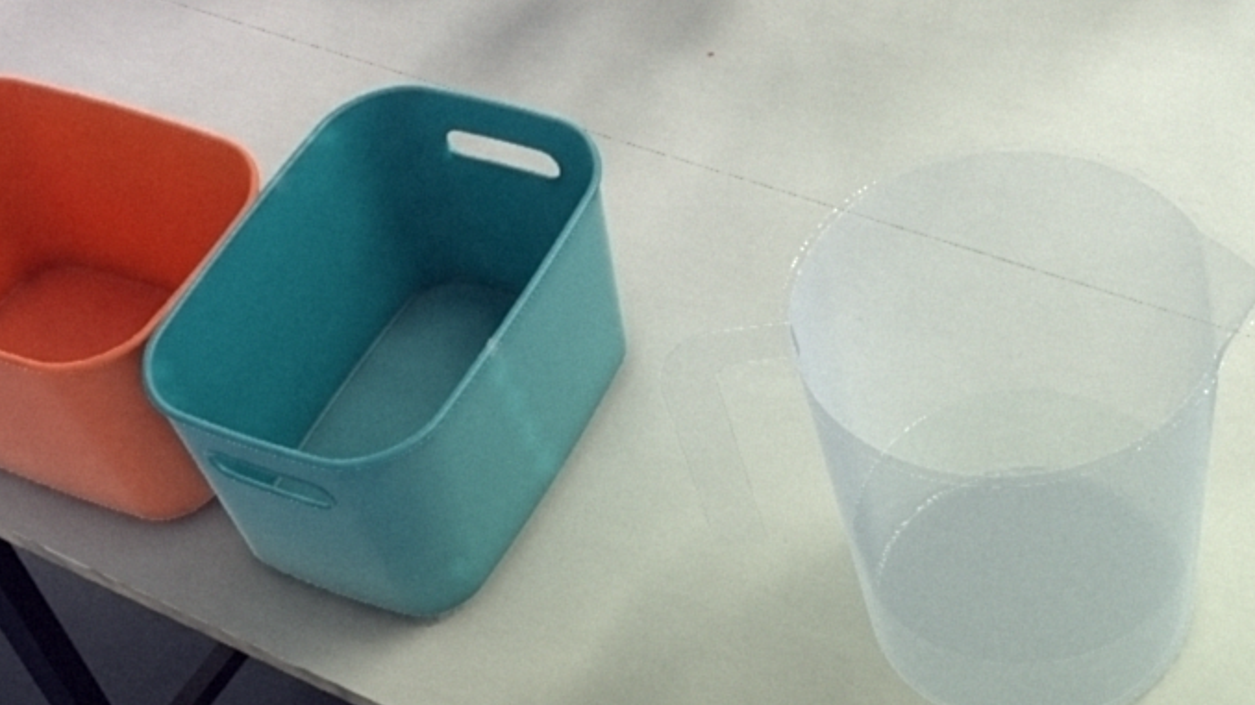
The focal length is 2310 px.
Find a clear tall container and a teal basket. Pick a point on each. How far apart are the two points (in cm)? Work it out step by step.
Clear tall container: pixel (980, 452), depth: about 115.4 cm
Teal basket: pixel (380, 441), depth: about 130.5 cm
Gap in the image plane: about 31.7 cm
Depth gap = 130.5 - 115.4 = 15.1 cm
Distance = sqrt(gap in the image plane^2 + depth gap^2) = sqrt(31.7^2 + 15.1^2) = 35.1 cm
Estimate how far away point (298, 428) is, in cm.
130.8
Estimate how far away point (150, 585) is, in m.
1.263
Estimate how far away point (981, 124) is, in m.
1.399
